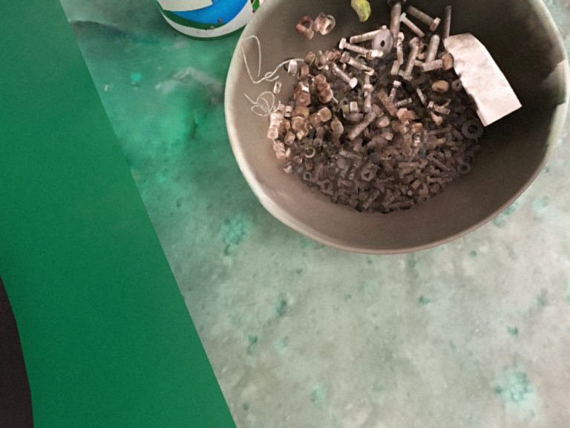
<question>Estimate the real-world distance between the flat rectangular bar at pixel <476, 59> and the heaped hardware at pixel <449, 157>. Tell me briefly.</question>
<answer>112 mm or so.</answer>
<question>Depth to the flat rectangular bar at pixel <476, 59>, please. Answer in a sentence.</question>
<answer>That's 369 mm.</answer>
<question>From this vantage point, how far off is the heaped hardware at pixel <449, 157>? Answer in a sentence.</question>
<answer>It's 373 mm away.</answer>
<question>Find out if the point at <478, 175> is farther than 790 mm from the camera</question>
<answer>No</answer>
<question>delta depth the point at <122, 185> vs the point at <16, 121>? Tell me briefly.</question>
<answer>Just about 65 mm.</answer>
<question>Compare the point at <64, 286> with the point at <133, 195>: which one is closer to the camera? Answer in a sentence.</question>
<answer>The point at <64, 286> is closest.</answer>
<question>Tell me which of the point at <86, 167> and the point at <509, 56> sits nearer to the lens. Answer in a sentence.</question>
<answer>The nearer one is the point at <86, 167>.</answer>
